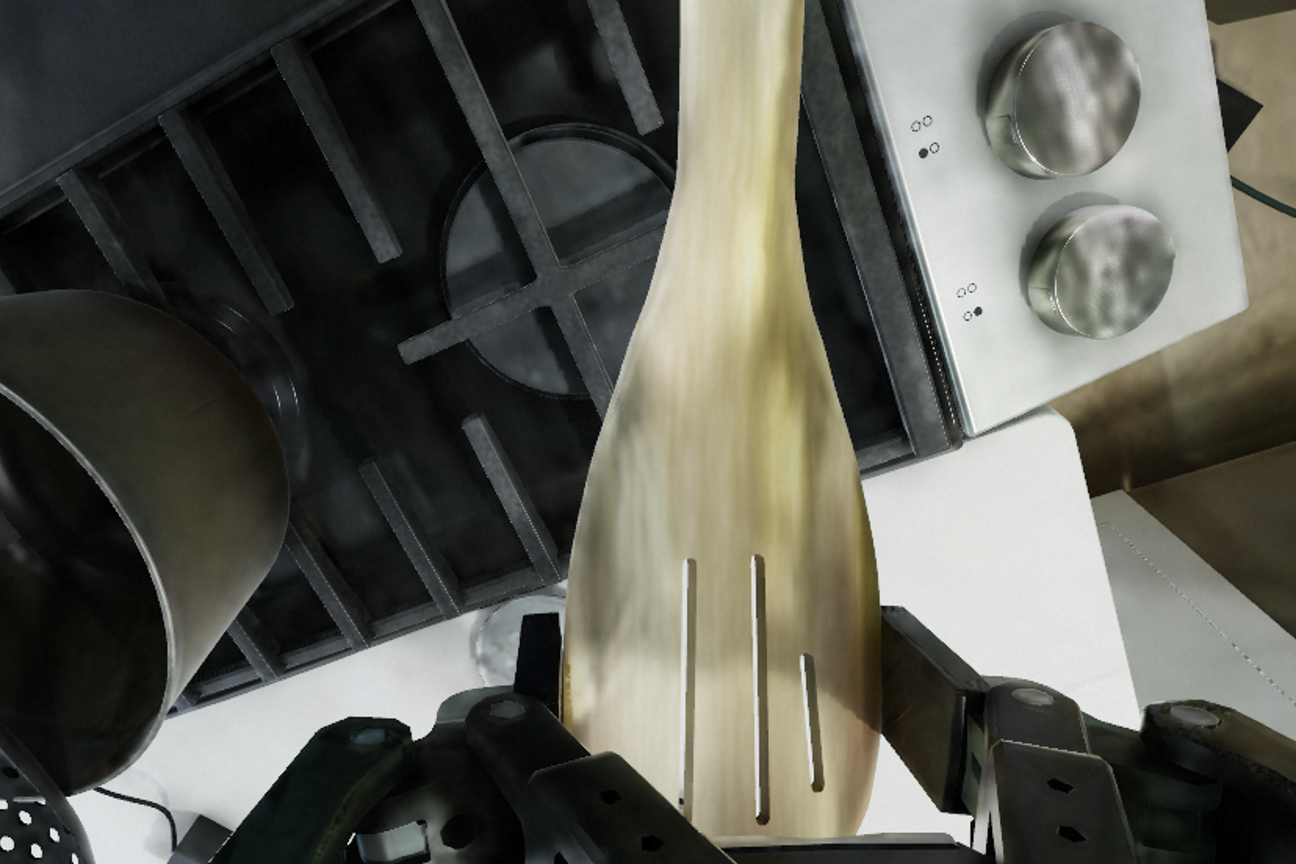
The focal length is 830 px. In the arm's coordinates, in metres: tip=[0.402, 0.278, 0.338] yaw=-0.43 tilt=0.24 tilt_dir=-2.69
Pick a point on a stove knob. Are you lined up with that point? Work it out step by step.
Stove knob: at (1035, 111)
Where the gripper would land: (696, 339)
Error right in the image ≈ 0.121 m
Error up in the image ≈ 0.098 m
Image right, in the arm's axes = (cos(yaw), sin(yaw)) = (cos(-0.43), sin(-0.43)) = (0.909, -0.417)
Image up, in the arm's axes = (-sin(yaw), cos(yaw)) = (0.417, 0.909)
Move = error right × image right + error up × image up = 0.121 × (0.909, -0.417) + 0.098 × (0.417, 0.909) = (0.151, 0.039) m
New position = tip + move = (0.402, 0.278) + (0.151, 0.039) = (0.553, 0.317) m
Length of the move = √(0.151² + 0.039²) = 0.156 m
Lined up (within 0.02 m)? 0.156 ≥ 0.02, so no
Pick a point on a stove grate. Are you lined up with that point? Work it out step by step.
Stove grate: at (315, 94)
Where the gripper would land: (696, 339)
Error right in the image ≈ -0.155 m
Error up in the image ≈ 0.108 m
Image right, in the arm's axes = (cos(yaw), sin(yaw)) = (cos(-0.43), sin(-0.43)) = (0.909, -0.417)
Image up, in the arm's axes = (-sin(yaw), cos(yaw)) = (0.417, 0.909)
Move = error right × image right + error up × image up = -0.155 × (0.909, -0.417) + 0.108 × (0.417, 0.909) = (-0.096, 0.163) m
New position = tip + move = (0.402, 0.278) + (-0.096, 0.163) = (0.306, 0.441) m
Length of the move = √((-0.096)² + 0.163²) = 0.189 m
Lined up (within 0.02 m)? 0.189 ≥ 0.02, so no
